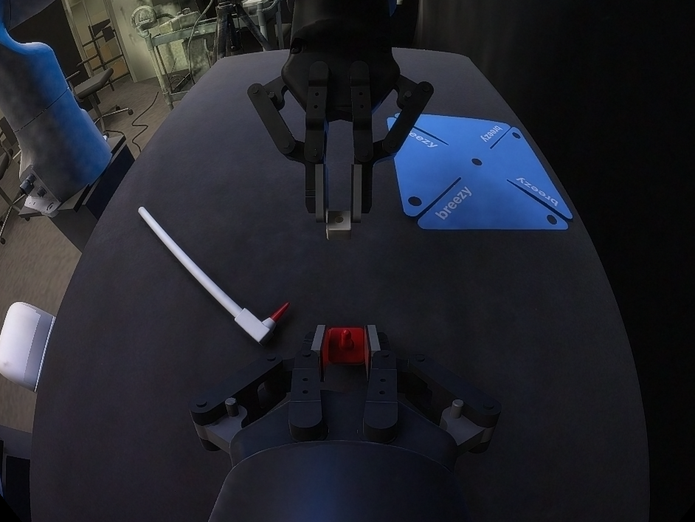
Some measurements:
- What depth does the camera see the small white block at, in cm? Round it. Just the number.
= 20
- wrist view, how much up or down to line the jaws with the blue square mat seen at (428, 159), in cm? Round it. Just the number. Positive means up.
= +14
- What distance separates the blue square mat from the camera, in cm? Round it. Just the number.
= 34
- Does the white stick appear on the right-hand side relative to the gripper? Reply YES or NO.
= NO
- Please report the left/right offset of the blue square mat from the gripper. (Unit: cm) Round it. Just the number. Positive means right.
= +9
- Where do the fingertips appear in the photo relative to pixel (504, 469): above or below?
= above
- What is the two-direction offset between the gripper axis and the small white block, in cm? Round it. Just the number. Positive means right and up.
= +0, +8
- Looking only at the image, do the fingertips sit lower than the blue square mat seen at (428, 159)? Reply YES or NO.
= YES
